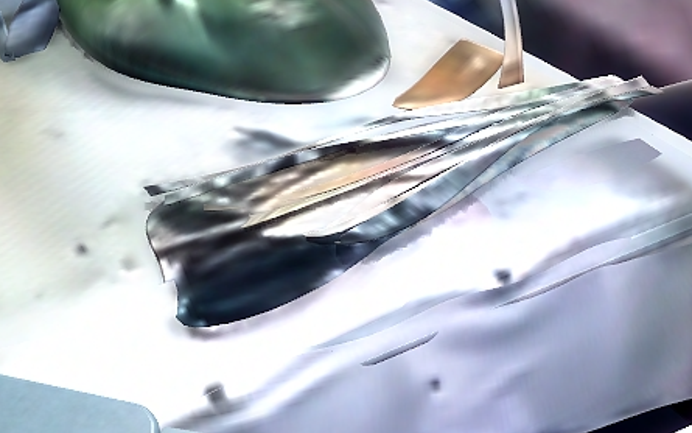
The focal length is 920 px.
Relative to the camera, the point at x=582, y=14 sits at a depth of 1363 millimeters.
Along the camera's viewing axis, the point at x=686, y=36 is 1410 millimeters out.
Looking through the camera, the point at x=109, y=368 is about 474 millimeters away.
